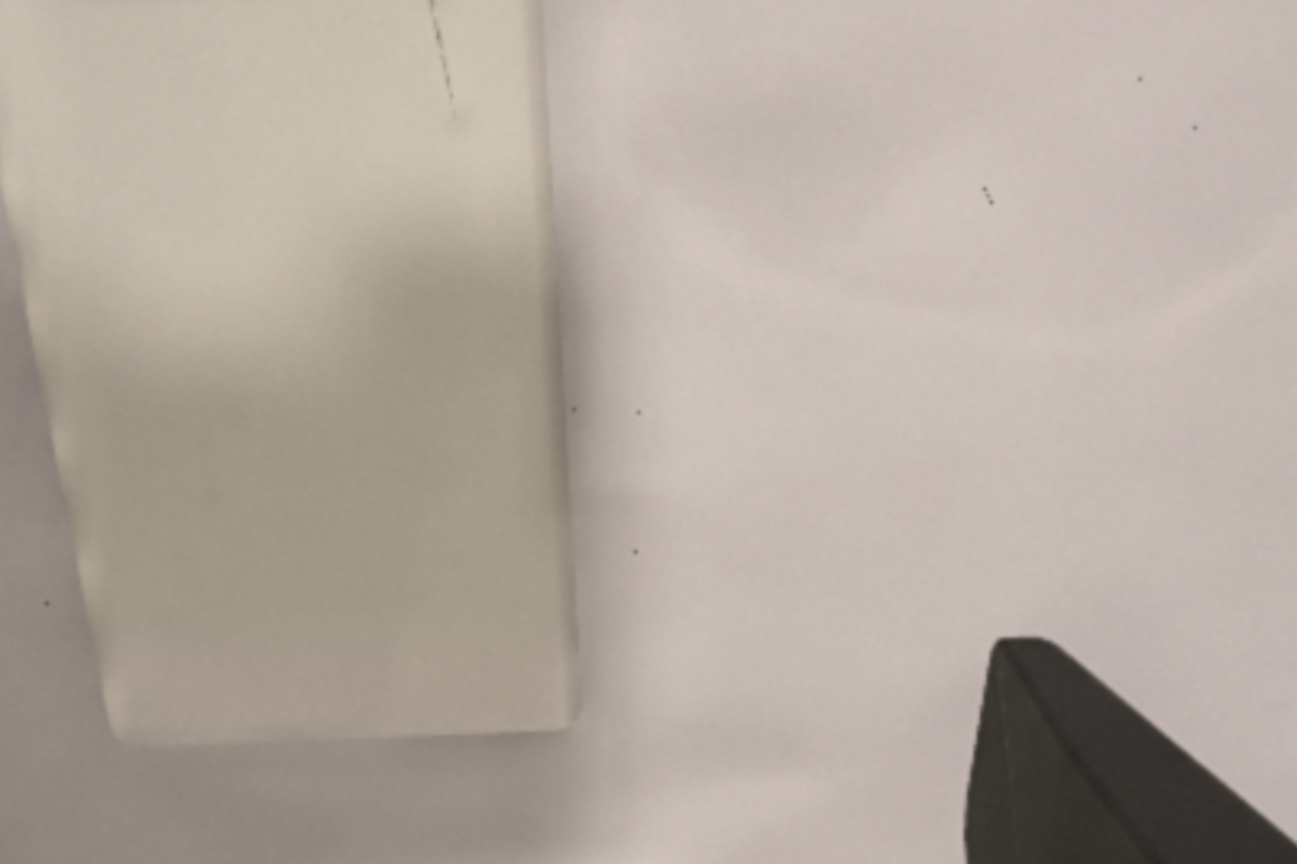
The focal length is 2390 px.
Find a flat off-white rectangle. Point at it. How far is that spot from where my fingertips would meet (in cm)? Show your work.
Where the fingertips would meet: pixel (402, 727), depth: about 13.0 cm
Flat off-white rectangle: pixel (266, 321), depth: about 19.6 cm
Forward = object depth - fingertip depth = 19.6 - 13.0 = 6.6 cm
Right of the fingertips: about -1.4 cm
Down from the fingertips: about -3.1 cm
Straight-line distance = sqrt(forward^2 + right^2 + down^2) = sqrt(6.6^2 + (-1.4)^2 + (-3.1)^2) = 7.4 cm
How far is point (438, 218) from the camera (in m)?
0.190
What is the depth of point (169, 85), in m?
0.184
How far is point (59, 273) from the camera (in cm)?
19.3
